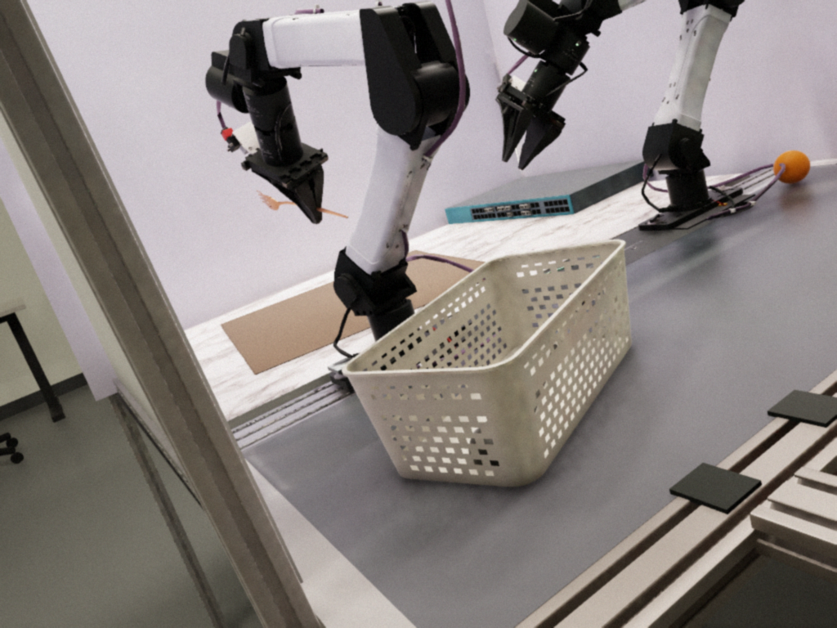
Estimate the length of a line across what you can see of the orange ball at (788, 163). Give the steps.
Actual size ≈ 5.4 cm
Edge pixels: (780, 155), (803, 178)
Size in pixels = sqrt((803 - 780)^2 + (178 - 155)^2) = 33 px
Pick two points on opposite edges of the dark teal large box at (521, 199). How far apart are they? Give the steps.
Actual size ≈ 49.6 cm
Edge pixels: (445, 211), (641, 181)
Size in pixels = sqrt((641 - 445)^2 + (211 - 181)^2) = 198 px
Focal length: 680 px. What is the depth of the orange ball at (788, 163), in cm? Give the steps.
Distance from the camera = focal length * actual size / size in pixels = 680 * 5.4 / 33 = 111.3 cm
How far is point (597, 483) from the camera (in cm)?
50.9
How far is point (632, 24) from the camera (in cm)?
149.9
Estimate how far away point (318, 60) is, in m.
0.768
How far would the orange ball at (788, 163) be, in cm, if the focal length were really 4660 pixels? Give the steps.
Distance from the camera = focal length * actual size / size in pixels = 4660 * 5.4 / 33 = 762.5 cm
